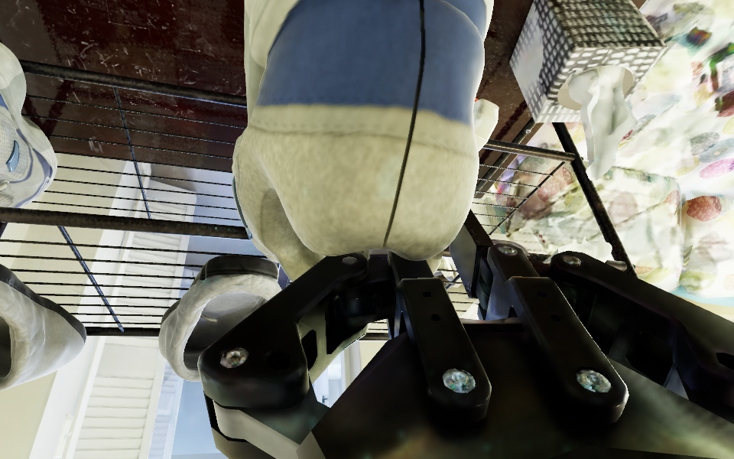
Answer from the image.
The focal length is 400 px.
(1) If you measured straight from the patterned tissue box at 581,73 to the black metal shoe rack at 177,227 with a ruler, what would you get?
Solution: 47.3 cm
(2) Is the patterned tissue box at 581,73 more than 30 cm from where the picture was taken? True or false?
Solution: true
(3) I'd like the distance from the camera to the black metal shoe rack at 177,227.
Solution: 34.8 cm
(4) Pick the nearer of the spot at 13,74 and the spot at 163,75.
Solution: the spot at 13,74
